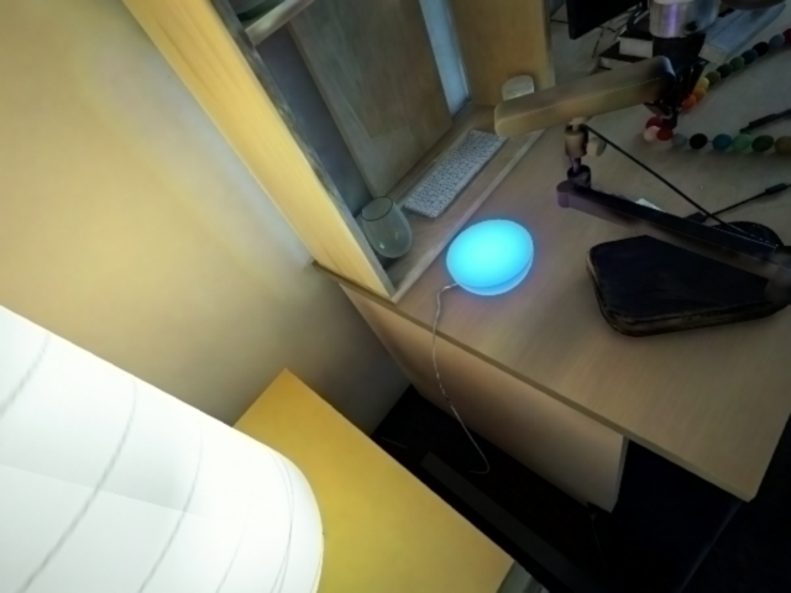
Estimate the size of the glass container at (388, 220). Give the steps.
Physical size ≈ 12.2 cm
Opposite edges: (372, 198), (400, 255)
Size in pixels = √((400 − 372)² + (255 − 198)²) = 64 px
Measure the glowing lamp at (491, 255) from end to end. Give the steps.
Physical size ≈ 14.4 cm
Opposite edges: (461, 286), (521, 226)
Size in pixels = √((521 − 461)² + (286 − 226)²) = 85 px
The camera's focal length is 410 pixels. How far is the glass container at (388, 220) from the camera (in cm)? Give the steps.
Distance = focal length × physical size ÷ size in pixels = 410 × 12.2 ÷ 64 = 78.2 cm
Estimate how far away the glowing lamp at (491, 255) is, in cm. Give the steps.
Distance = focal length × physical size ÷ size in pixels = 410 × 14.4 ÷ 85 = 69.5 cm
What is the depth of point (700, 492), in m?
0.932
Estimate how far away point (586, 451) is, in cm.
76.2
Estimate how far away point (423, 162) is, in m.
1.011
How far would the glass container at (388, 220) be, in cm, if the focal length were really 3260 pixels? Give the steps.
Distance = focal length × physical size ÷ size in pixels = 3260 × 12.2 ÷ 64 = 621.4 cm
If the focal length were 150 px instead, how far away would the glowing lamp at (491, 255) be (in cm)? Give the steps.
Distance = focal length × physical size ÷ size in pixels = 150 × 14.4 ÷ 85 = 25.4 cm
